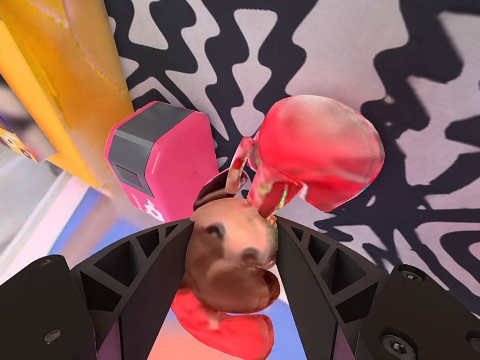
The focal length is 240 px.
Which way is the colourful flat square @ (5, 110) from the fingertips, left or right, and how far (meters)?
0.168 left
Up or down in the image to point at the colourful flat square @ (5, 110)?
up
how far is the colourful flat square @ (5, 110) in front of gripper along the direction its pointing
Use meters. Just the number.
0.069
